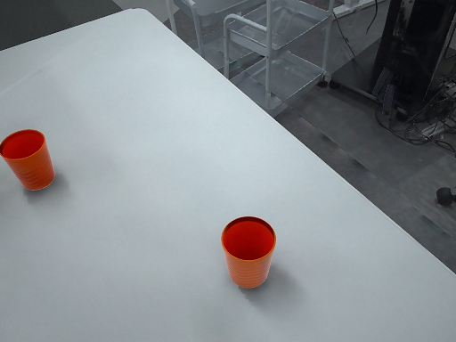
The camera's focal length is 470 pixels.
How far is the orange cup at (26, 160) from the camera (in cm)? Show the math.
Physical size ≈ 9.5 cm
Endpoints: (18, 131), (35, 189)
Size in pixels = sqrt((35 - 18)^2 + (189 - 131)^2) = 60 px
Distance = focal length * physical size / size in pixels = 470 * 9.5 / 60 = 74.4 cm
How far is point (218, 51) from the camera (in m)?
2.17
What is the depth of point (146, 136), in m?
0.83
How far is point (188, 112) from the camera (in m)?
0.87
